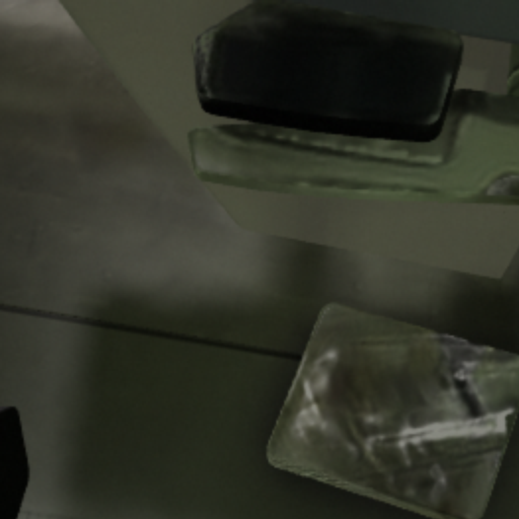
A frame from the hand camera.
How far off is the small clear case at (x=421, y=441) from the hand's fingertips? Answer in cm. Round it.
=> 10 cm
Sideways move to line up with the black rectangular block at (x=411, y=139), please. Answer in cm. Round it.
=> right by 2 cm
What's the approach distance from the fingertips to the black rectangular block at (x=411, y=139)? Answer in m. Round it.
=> 0.03 m
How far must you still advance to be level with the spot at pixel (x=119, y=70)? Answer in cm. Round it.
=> 9 cm
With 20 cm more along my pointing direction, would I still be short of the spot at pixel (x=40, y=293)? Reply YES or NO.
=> NO
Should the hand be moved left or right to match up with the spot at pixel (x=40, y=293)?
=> left
